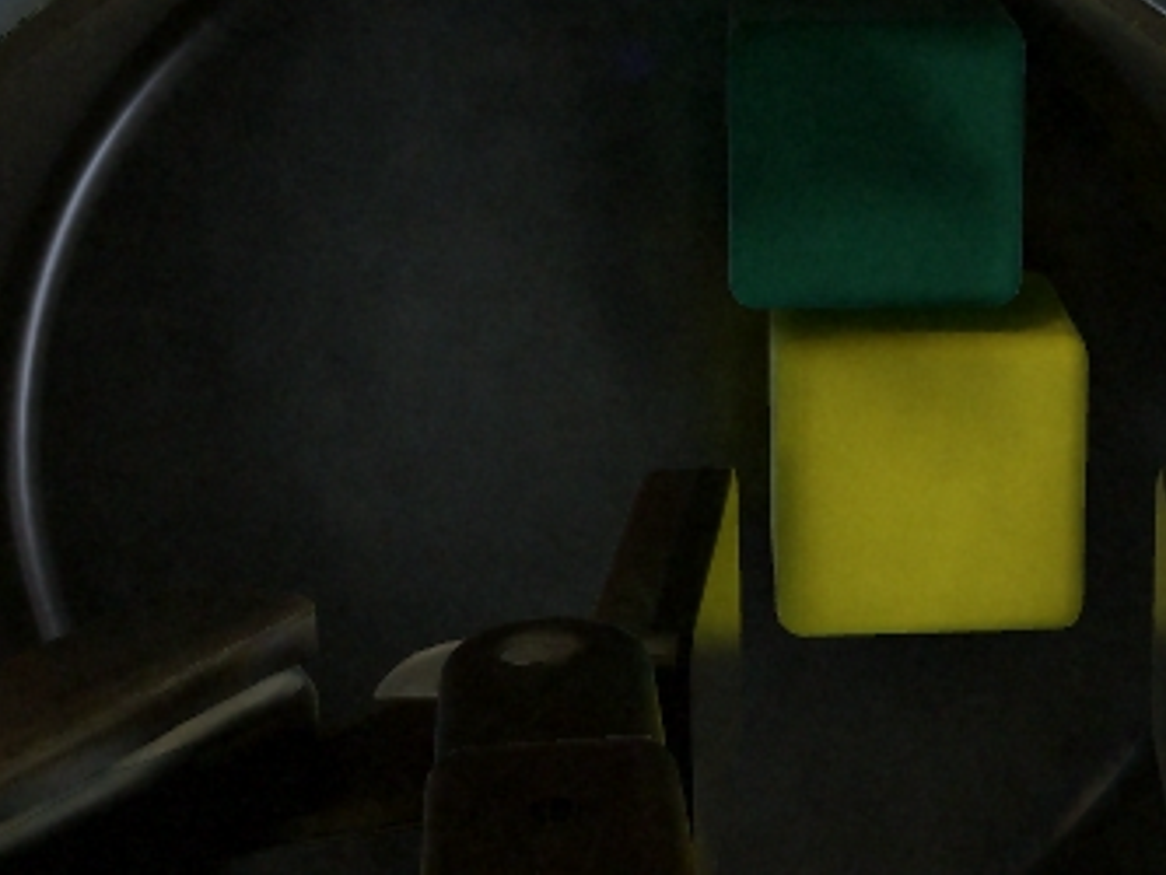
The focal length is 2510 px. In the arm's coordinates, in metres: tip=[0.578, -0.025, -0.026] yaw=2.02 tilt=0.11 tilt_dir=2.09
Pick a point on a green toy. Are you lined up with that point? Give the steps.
Green toy: pixel (905, 218)
Going straight down, the gripper lands at: (921, 488)
Gap right in the picture ≈ -0.001 m
Gap up in the picture ≈ 0.023 m
Picture right, in the arm's axes = (cos(yaw), sin(yaw)) = (cos(2.02), sin(2.02)) = (-0.434, 0.901)
Picture up, in the arm's axes = (-sin(yaw), cos(yaw)) = (-0.901, -0.434)
Move = gap right × picture right + gap up × picture up = -0.001 × (-0.434, 0.901) + 0.023 × (-0.901, -0.434) = (-0.020, -0.011) m
Goal = tip + move = (0.578, -0.025) + (-0.020, -0.011) = (0.558, -0.036) m
Distance to move = √((-0.020)² + (-0.011)²) = 0.023 m
Lined up (within 0.02 m)? 0.023 ≥ 0.02, so no
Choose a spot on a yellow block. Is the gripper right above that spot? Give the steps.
Yellow block: pixel (926, 414)
Going straight down, the gripper lands at: (921, 488)
Gap right in the picture ≈ 0.000 m
Gap up in the picture ≈ 0.007 m
Picture right, in the arm's axes = (cos(yaw), sin(yaw)) = (cos(2.02), sin(2.02)) = (-0.434, 0.901)
Picture up, in the arm's axes = (-sin(yaw), cos(yaw)) = (-0.901, -0.434)
Move = gap right × picture right + gap up × picture up = 0.000 × (-0.434, 0.901) + 0.007 × (-0.901, -0.434) = (-0.006, -0.003) m
Goal = tip + move = (0.578, -0.025) + (-0.006, -0.003) = (0.572, -0.028) m
Distance to move = √((-0.006)² + (-0.003)²) = 0.007 m
Lined up (within 0.02 m)? 0.007 < 0.02, so yes
